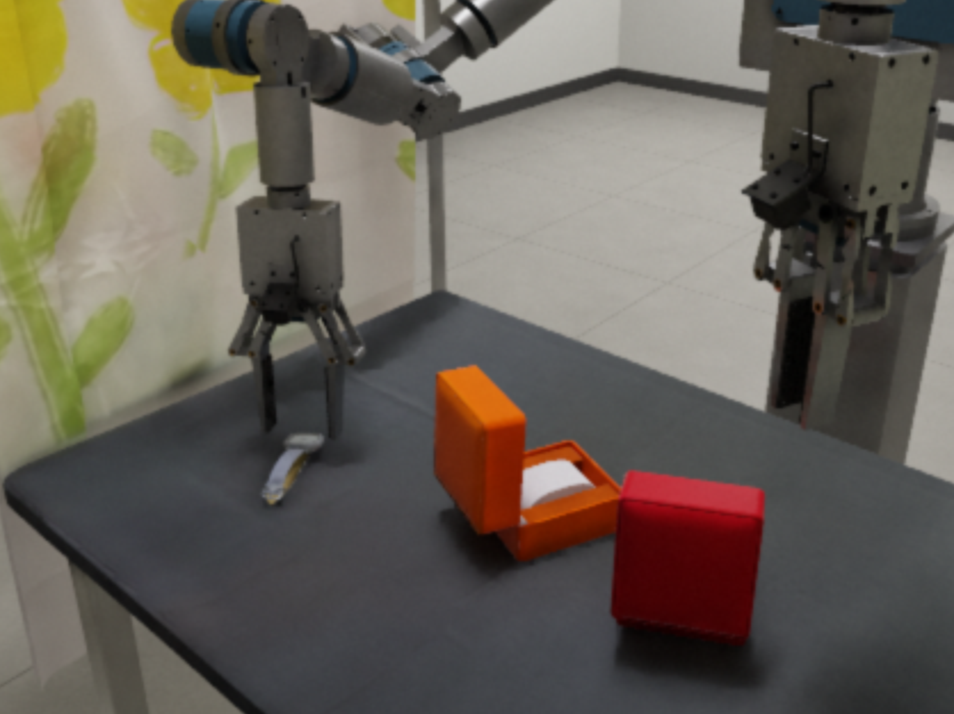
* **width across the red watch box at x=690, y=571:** 9.8 centimeters.
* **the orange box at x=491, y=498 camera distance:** 81.3 centimeters.
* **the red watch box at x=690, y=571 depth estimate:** 70.8 centimeters.
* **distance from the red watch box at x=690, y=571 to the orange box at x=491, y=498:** 17.9 centimeters.
